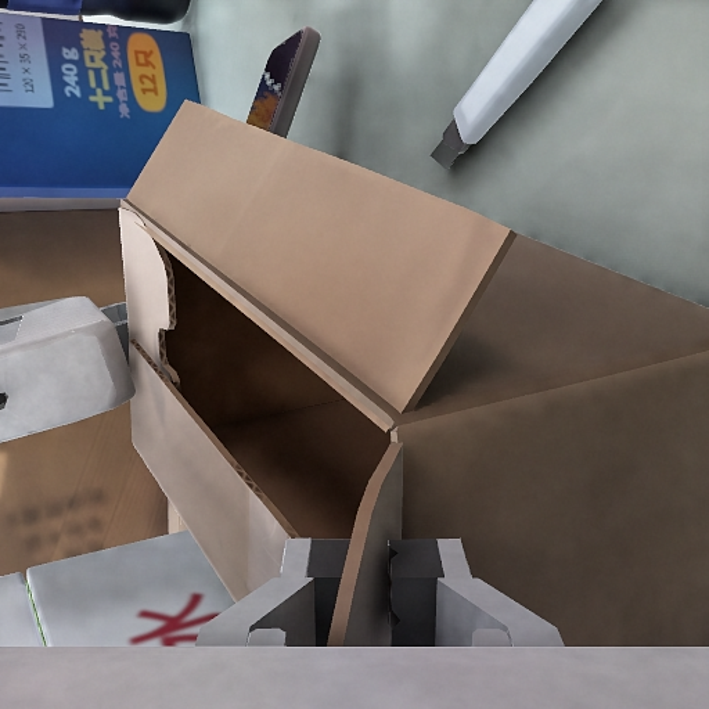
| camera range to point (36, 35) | 0.590 m. |
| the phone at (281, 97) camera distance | 0.383 m. |
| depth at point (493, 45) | 0.334 m. |
